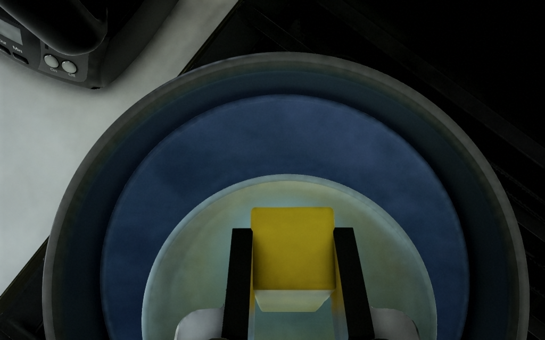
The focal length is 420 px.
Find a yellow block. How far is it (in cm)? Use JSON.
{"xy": [309, 279], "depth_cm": 12.6}
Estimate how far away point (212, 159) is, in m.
0.241
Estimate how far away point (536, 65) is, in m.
0.256
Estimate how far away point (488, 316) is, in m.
0.178
